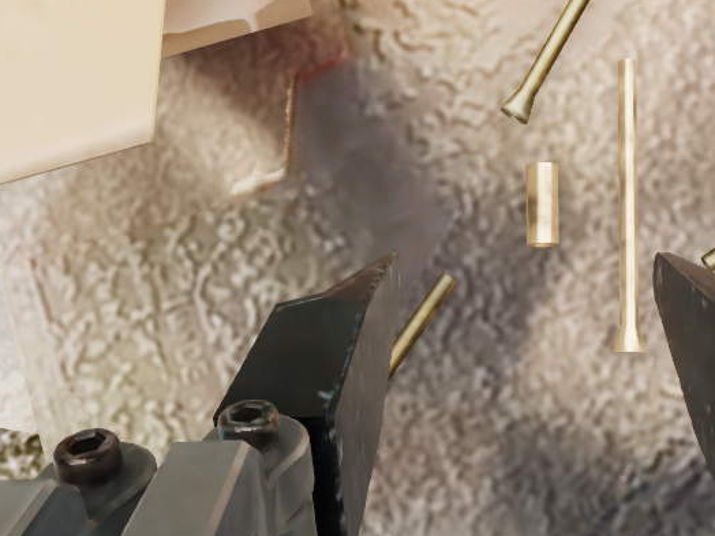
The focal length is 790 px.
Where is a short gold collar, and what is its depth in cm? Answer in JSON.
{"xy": [539, 184], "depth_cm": 20.2}
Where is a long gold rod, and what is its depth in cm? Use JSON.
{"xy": [626, 154], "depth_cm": 20.3}
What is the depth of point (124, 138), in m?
0.140
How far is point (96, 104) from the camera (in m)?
0.141
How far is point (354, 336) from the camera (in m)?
0.093
